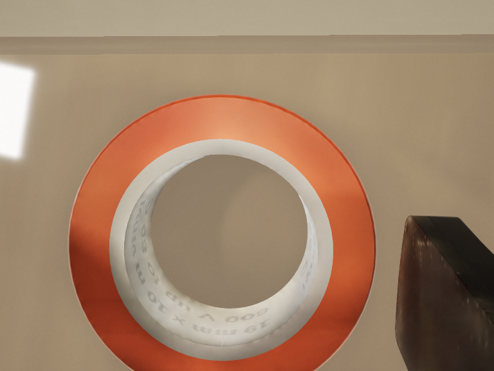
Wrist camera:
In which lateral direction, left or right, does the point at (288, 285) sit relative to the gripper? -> I'd say right.
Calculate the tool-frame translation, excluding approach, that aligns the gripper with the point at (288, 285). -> Move the gripper 0.7 in to the right and 0.5 in down.
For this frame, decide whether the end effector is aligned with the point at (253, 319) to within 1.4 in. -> Yep.
